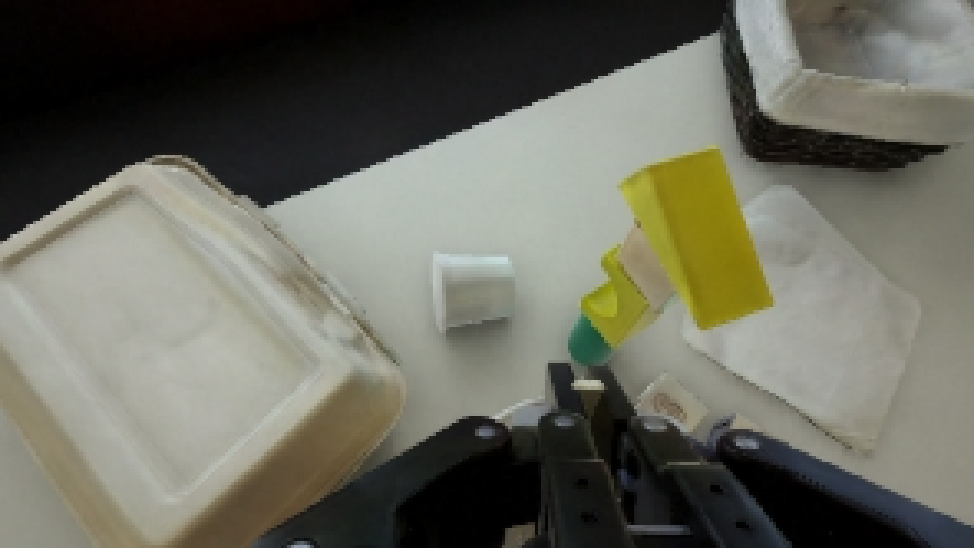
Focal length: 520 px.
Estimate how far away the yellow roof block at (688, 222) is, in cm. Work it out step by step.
Actual span ≈ 5.9 cm
Edge pixels: (666, 158), (723, 322)
Span in pixels = √((723 − 666)² + (322 − 158)²) = 174 px
Distance = focal length × actual span ÷ span in pixels = 520 × 5.9 ÷ 174 = 17.6 cm
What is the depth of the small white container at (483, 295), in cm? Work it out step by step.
Actual span ≈ 4.8 cm
Edge pixels: (433, 292), (514, 292)
Span in pixels = 514 − 433 = 81 px
Distance = focal length × actual span ÷ span in pixels = 520 × 4.8 ÷ 81 = 30.8 cm
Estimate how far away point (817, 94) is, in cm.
32.2
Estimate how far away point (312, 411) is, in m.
0.233
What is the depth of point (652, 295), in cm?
20.7
